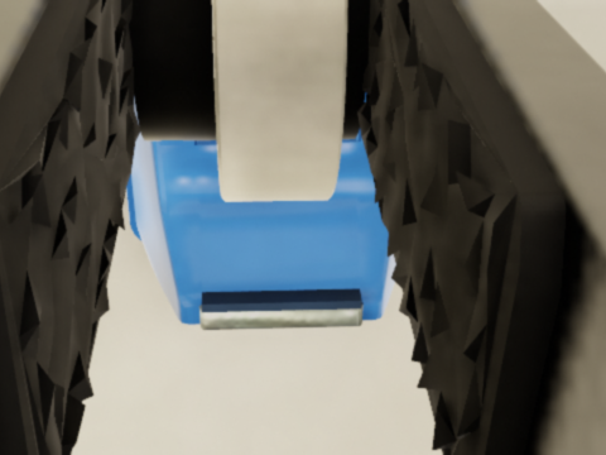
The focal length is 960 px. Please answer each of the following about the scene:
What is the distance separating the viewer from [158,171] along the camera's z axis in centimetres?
14.5

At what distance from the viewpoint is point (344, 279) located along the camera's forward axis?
146 millimetres

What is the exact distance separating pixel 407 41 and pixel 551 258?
3.1 cm

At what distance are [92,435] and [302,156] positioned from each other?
0.148 meters

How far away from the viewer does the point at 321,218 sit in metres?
0.147

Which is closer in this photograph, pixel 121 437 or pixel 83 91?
pixel 83 91

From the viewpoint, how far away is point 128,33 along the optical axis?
0.086 meters

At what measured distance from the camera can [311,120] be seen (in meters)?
0.086

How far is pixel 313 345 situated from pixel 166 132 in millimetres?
119

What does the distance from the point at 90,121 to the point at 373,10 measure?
3.2cm

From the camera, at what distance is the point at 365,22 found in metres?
0.088

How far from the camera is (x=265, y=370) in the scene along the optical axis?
8.31 inches

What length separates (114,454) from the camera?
0.222 metres

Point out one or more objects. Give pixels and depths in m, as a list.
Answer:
- white tape roll (261,52): 0.082 m

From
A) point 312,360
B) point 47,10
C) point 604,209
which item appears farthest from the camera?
point 312,360

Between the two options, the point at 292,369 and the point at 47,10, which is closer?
the point at 47,10

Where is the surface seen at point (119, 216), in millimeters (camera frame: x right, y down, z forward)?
(-15, -1, 77)

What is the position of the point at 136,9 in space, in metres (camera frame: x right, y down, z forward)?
(-0.015, -0.020, 0.086)
